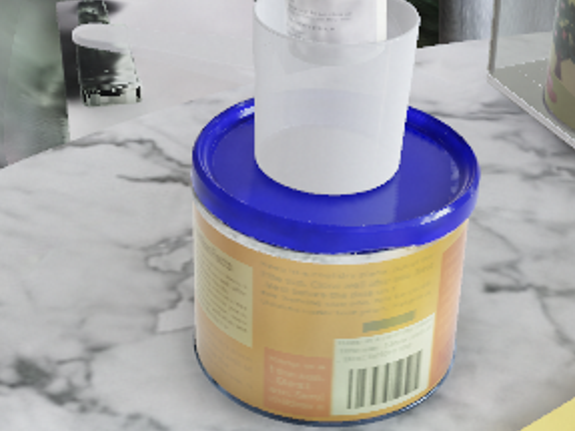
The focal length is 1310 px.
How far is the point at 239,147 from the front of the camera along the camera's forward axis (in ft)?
1.32

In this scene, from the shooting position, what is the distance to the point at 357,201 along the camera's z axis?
377 millimetres

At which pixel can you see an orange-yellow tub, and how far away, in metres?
[309, 317], 0.375 metres

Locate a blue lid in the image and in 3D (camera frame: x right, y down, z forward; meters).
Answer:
(425, 181), at (0.041, -0.010, 0.390)

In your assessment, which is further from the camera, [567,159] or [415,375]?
[567,159]

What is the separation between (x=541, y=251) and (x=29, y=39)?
0.90 meters

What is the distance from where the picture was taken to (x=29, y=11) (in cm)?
132.3

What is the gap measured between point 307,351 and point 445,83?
241 mm

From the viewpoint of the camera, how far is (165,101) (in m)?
1.15

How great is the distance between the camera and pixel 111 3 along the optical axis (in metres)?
1.33

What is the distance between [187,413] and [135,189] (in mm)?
132

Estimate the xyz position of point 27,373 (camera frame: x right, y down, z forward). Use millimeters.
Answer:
(-82, 50, 415)

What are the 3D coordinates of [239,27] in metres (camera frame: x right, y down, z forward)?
(-0.047, -0.185, 1.286)

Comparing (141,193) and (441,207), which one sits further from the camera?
(141,193)

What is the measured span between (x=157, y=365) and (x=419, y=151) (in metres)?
0.11

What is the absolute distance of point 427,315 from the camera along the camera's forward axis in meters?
0.39

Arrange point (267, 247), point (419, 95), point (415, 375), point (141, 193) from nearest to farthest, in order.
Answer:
point (267, 247), point (415, 375), point (141, 193), point (419, 95)

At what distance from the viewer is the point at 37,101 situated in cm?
120.0

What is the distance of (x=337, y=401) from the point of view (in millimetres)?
391
